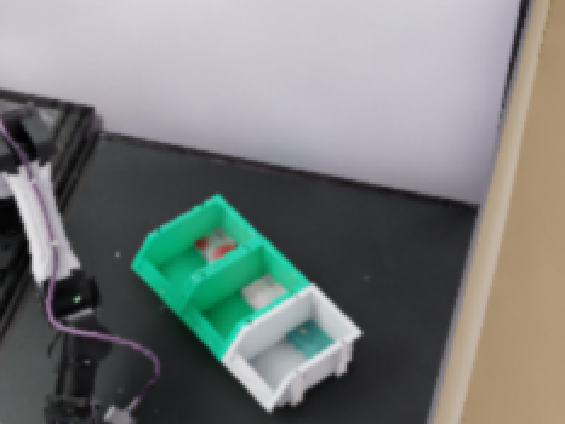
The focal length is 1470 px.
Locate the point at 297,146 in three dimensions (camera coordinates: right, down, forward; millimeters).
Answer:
(25, -115, 2602)

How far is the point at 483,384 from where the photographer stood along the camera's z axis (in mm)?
3248

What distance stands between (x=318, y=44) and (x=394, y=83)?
0.457 feet

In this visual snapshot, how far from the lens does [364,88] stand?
2.458 metres

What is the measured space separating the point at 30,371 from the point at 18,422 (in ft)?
0.313

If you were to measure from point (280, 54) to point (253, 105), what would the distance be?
5.40 inches

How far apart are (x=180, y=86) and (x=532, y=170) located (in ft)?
4.482

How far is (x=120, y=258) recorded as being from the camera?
2.433m

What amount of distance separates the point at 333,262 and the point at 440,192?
0.276 m

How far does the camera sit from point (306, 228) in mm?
2481

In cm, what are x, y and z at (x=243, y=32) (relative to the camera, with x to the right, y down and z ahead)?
(-6.4, -29.5, 243.5)

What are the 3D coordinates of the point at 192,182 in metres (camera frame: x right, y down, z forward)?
(-0.155, -0.051, 2.547)

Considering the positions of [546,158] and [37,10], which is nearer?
[37,10]

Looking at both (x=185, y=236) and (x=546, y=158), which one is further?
(x=546, y=158)

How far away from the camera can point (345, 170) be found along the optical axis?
2.616m

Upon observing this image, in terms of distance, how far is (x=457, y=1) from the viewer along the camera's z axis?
227.5cm

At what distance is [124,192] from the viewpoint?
8.300ft

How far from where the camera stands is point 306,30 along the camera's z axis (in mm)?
2396

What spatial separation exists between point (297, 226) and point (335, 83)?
0.810 ft

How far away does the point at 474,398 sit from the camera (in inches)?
126.84
